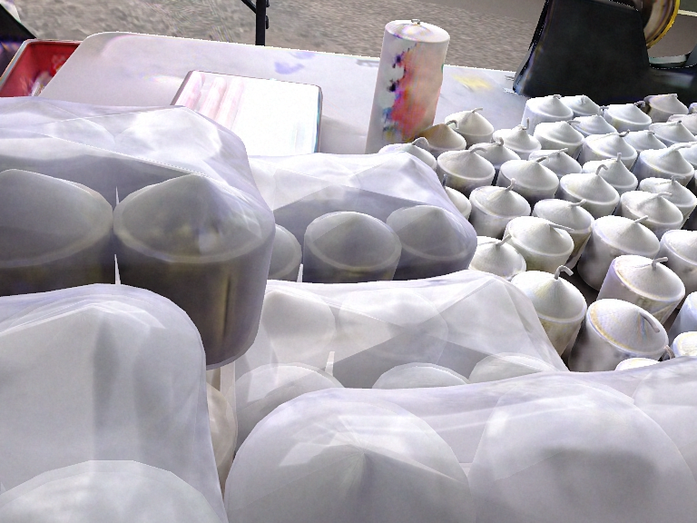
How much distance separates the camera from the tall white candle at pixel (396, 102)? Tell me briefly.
39 centimetres or so.

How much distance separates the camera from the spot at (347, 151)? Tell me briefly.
45 centimetres or so.

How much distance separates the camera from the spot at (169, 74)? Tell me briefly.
52 centimetres or so.

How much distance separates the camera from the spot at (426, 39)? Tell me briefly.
37 centimetres or so.

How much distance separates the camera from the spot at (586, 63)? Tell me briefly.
56 centimetres or so.

